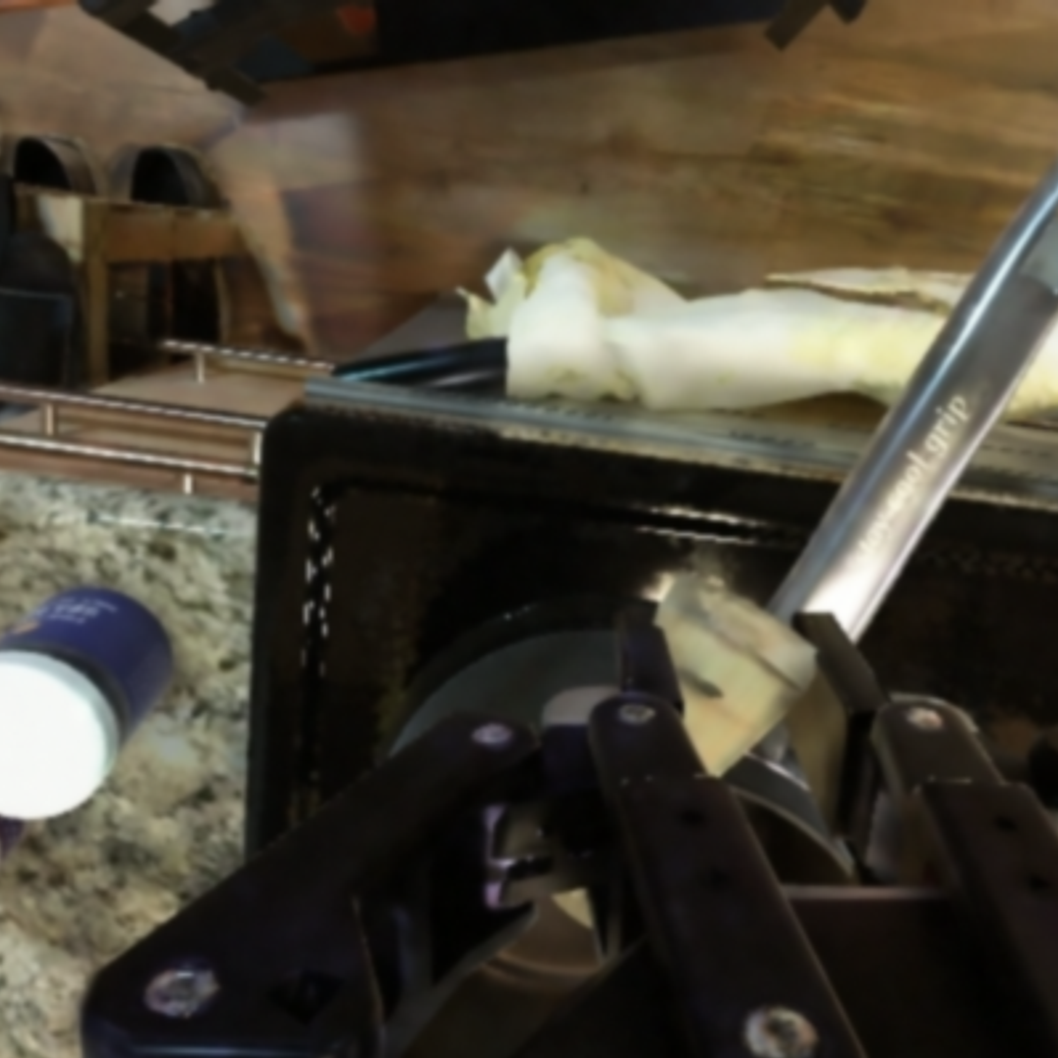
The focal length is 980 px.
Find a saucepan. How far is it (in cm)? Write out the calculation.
Location: (847, 542)
Edges: (927, 352), (1007, 404)
Span in pixels = √((1007 − 927)² + (404 − 352)²) = 95 px
Physical span ≈ 2.5 cm
Depth = focal length × physical span ÷ span in pixels = 980 × 2.5 ÷ 95 = 25.8 cm
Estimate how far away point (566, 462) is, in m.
0.367
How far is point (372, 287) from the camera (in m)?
1.210
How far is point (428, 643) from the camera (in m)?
0.393
